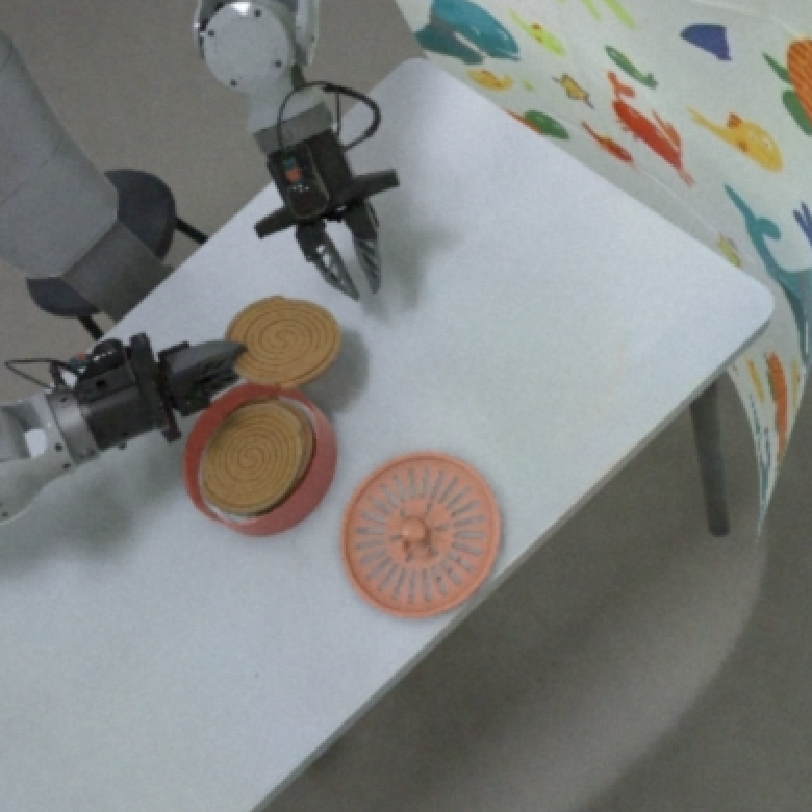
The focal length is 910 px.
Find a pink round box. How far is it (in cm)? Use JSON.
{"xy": [311, 492], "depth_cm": 91.1}
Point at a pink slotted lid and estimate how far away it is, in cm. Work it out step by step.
Location: (419, 544)
Opposite edges: (360, 594), (479, 475)
Apparent size = √((479 - 360)² + (594 - 475)²) = 168 px
True size ≈ 16.1 cm
Distance from the camera = focal length · true size / apparent size = 910 · 16.1 / 168 = 87.2 cm
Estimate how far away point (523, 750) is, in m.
1.45
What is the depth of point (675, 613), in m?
1.47
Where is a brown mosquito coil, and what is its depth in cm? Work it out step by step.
Location: (280, 323)
Opposite edges: (227, 329), (336, 354)
Apparent size = √((336 - 227)² + (354 - 329)²) = 112 px
True size ≈ 11.8 cm
Distance from the camera = focal length · true size / apparent size = 910 · 11.8 / 112 = 95.9 cm
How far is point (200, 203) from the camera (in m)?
2.27
